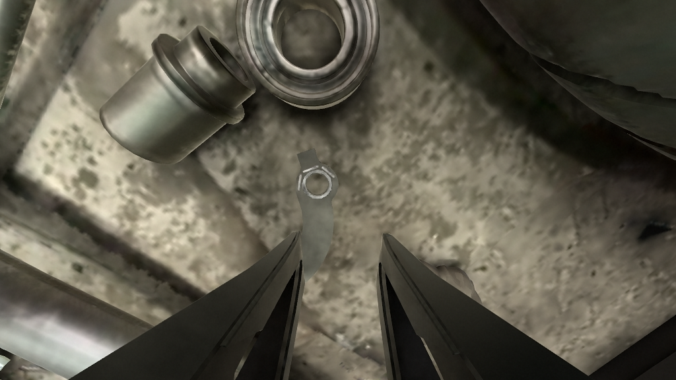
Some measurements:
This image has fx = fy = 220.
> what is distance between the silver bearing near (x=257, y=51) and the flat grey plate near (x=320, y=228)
Around 8.1 centimeters
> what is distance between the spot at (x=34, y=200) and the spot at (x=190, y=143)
Around 9.5 centimeters
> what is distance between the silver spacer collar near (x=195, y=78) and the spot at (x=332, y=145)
Around 5.7 centimeters
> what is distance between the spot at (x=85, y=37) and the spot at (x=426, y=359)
Around 17.5 centimeters
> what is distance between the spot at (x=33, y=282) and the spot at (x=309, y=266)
Around 10.6 centimeters
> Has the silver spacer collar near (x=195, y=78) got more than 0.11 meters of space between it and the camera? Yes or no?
No
